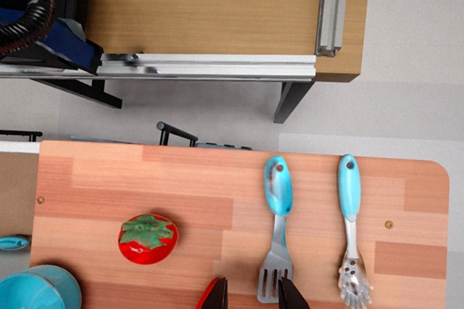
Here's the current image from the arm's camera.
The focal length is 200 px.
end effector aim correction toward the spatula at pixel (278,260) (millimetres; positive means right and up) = 25, 12
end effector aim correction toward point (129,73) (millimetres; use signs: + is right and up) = -121, 189
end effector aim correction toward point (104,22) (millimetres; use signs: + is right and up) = -161, 254
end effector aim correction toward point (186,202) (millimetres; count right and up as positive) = -62, 62
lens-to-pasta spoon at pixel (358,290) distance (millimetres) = 174
